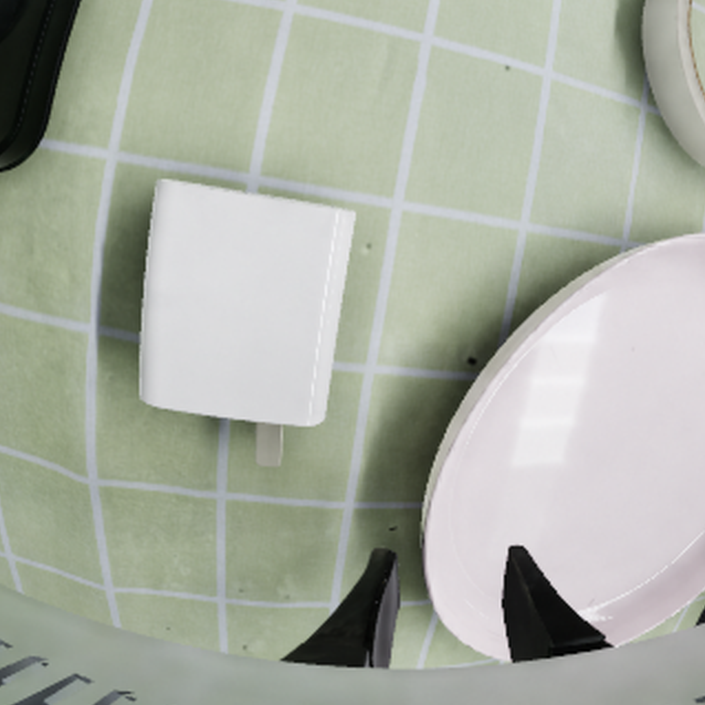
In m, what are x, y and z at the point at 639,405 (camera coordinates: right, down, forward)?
(0.102, 0.024, 0.168)

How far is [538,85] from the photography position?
129 millimetres

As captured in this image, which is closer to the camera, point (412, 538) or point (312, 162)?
point (312, 162)

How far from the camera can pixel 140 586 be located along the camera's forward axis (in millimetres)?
163

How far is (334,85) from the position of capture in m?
0.122

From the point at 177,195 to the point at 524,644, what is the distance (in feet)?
0.429

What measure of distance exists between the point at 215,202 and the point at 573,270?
10.9cm

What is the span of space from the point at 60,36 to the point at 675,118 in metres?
0.189

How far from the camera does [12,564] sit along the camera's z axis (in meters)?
0.156

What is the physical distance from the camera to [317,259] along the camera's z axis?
0.108 meters

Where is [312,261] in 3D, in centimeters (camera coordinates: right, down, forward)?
(-0.8, -1.9, 10.8)

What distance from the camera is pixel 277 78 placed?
119 mm

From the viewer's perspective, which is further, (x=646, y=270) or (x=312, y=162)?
(x=646, y=270)

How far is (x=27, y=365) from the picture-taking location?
133mm

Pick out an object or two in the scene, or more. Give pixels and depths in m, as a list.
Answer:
- pink plate (681, 427): 0.176 m
- white block (264, 363): 0.113 m
- white tape roll (688, 118): 0.126 m

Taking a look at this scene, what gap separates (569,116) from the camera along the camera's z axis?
0.133 m
